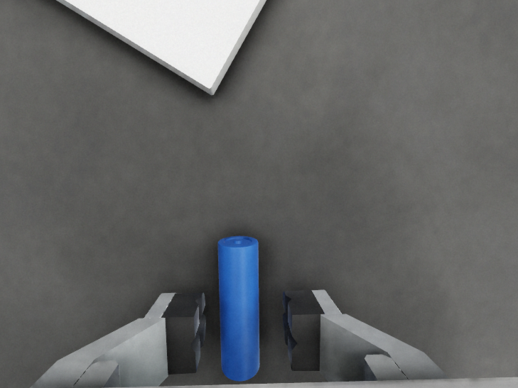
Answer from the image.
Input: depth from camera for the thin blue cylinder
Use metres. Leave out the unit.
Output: 0.082
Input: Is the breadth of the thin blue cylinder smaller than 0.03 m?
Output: Yes
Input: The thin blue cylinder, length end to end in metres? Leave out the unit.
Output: 0.051
